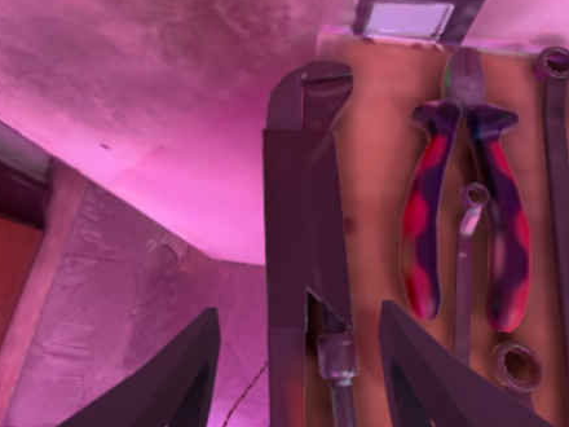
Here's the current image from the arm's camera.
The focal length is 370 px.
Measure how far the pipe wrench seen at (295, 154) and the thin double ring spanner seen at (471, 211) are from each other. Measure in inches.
3.5
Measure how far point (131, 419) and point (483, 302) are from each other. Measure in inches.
6.4
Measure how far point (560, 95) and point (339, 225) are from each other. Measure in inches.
5.8
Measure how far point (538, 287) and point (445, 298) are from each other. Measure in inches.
1.8
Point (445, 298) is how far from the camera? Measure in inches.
6.9
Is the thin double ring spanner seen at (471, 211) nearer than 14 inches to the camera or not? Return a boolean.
True
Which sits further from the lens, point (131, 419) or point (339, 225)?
point (339, 225)
